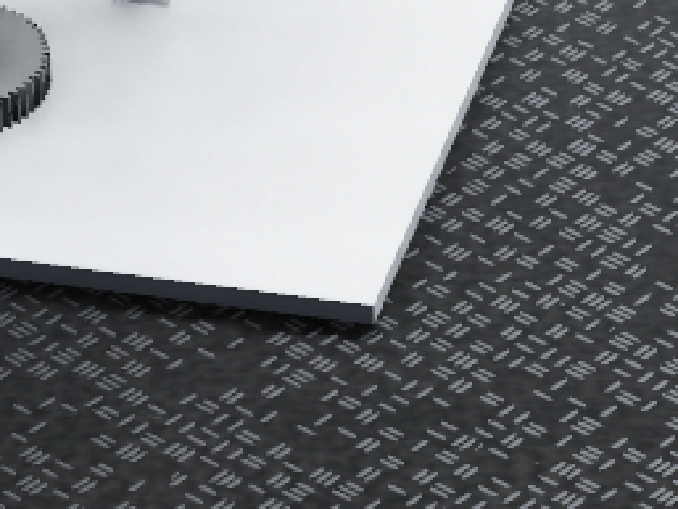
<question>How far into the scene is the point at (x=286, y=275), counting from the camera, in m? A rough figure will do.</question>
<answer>Around 1.1 metres</answer>
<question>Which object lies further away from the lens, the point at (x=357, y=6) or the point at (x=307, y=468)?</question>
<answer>The point at (x=357, y=6)</answer>
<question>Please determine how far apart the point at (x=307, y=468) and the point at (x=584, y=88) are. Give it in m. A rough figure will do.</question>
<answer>Around 0.2 metres</answer>
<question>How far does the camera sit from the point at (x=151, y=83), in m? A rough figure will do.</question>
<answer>Around 1.2 metres</answer>
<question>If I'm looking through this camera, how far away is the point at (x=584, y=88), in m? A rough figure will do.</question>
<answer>Around 1.2 metres</answer>
